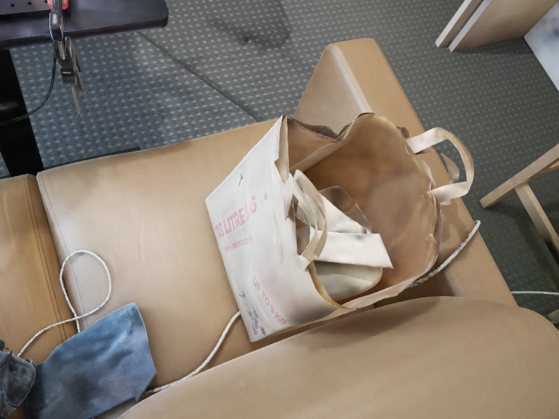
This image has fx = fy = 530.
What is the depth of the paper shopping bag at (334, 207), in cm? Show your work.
Actual size: about 46.4 cm
Opposite edges: (217, 243), (473, 165)
Apparent size = sqrt((473 - 217)^2 + (243 - 165)^2) = 268 px
Distance from the camera = focal length * actual size / apparent size = 530 * 46.4 / 268 = 91.8 cm
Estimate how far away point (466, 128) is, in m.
2.00
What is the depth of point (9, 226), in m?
0.98
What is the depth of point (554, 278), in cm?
181.3
